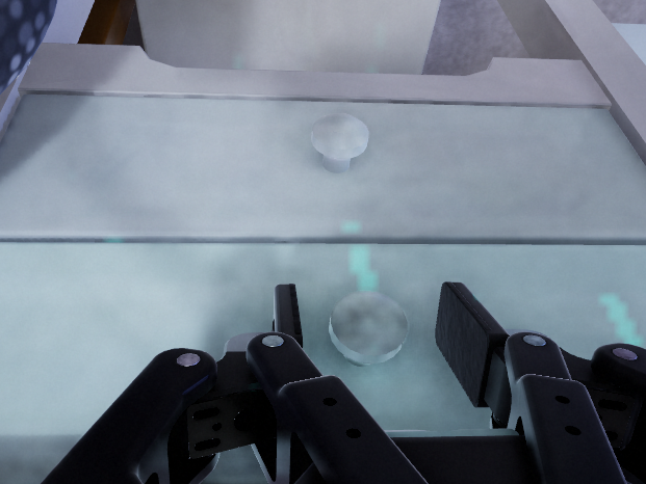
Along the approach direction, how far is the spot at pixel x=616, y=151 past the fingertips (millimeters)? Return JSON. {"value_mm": 96}
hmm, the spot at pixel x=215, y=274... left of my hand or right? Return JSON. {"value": "left"}
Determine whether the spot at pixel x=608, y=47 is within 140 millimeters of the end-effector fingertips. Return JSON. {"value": false}
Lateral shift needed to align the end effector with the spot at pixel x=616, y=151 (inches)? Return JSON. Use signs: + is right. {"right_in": 5.4}
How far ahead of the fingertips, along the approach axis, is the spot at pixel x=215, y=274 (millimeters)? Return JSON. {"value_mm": 30}
